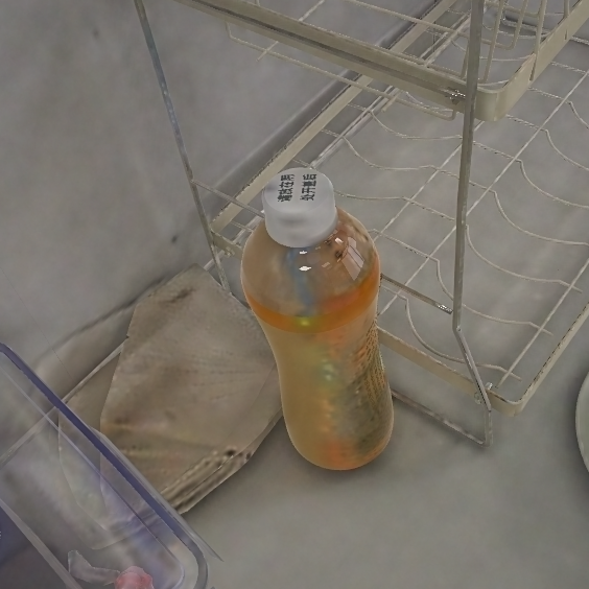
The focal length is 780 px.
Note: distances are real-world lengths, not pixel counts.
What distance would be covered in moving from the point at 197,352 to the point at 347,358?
0.155 metres

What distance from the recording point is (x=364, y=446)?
45.2 centimetres

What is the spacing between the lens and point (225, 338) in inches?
20.36

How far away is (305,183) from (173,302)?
0.222m

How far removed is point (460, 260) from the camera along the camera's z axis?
0.362 metres

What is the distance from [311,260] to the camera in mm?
336

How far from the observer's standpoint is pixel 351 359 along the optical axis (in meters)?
0.389

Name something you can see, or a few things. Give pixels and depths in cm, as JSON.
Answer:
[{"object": "orange juice bottle", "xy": [337, 427], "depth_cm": 43.3}]

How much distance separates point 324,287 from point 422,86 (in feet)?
0.308

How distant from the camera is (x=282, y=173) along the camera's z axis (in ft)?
1.096

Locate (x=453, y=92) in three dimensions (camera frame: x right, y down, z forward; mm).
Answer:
(60, -76, 295)

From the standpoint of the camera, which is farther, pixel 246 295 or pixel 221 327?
pixel 221 327

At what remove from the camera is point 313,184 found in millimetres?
328

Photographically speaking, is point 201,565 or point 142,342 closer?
point 201,565

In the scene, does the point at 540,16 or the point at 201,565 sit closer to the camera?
the point at 540,16

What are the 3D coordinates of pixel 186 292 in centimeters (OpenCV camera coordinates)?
(-7.4, -0.1, 52.9)

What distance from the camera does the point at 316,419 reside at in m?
0.430

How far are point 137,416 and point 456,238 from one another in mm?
244
